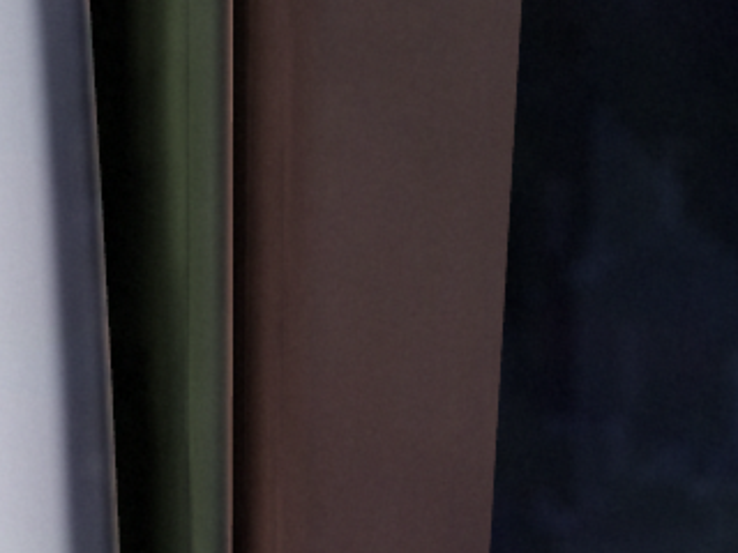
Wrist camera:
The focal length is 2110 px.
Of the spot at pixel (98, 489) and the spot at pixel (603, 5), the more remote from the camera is the spot at pixel (603, 5).
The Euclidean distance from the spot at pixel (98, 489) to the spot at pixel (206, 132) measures 3.4 cm.
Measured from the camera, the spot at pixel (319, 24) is 19.8 cm away.
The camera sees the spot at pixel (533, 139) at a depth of 65.1 cm.
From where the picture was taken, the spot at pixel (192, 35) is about 19.3 cm away.
